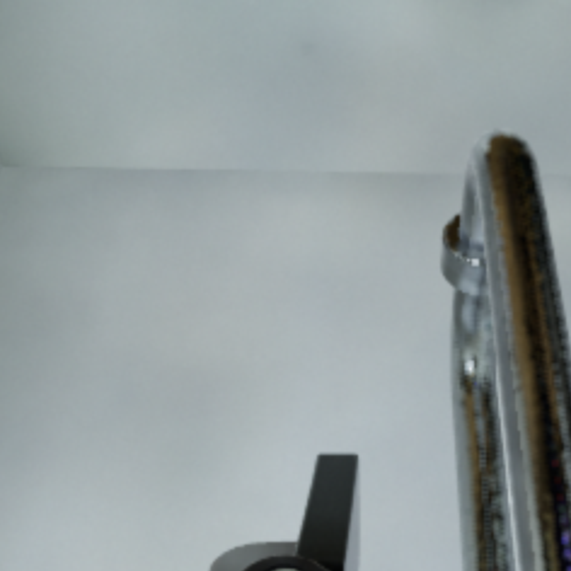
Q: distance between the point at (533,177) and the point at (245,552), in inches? 6 in or so.
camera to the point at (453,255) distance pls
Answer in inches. The depth is 12 in.
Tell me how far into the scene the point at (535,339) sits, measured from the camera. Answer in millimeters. The point at (535,339) sits about 208 mm away.
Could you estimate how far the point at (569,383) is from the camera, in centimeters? Estimated at 20 cm.
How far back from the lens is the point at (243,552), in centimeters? Estimated at 13 cm.
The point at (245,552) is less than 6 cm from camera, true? No.
